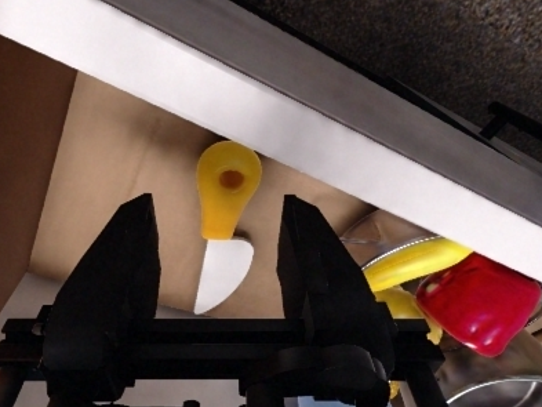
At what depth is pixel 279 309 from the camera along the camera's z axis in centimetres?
22.5

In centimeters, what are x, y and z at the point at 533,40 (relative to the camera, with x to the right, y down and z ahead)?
(39.7, -25.8, 60.1)

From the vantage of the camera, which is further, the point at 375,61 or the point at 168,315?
the point at 375,61

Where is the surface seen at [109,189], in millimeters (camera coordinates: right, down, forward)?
(-77, -6, 150)

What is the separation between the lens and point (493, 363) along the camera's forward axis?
0.194 m

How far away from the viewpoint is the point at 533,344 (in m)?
0.215

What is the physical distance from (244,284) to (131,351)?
0.437ft

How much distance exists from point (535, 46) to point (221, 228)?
675 millimetres

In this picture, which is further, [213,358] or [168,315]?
[168,315]

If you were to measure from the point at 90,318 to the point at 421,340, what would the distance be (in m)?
0.075

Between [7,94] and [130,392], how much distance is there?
0.480 feet

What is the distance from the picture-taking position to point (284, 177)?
162 millimetres

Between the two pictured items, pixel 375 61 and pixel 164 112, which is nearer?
pixel 164 112

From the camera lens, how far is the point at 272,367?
65mm

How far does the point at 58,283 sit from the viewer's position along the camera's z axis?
0.178m

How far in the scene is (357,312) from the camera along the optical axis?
0.078m

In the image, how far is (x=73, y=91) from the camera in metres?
0.120

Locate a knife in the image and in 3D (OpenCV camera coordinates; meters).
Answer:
[236,182], at (-0.017, -0.009, 0.142)
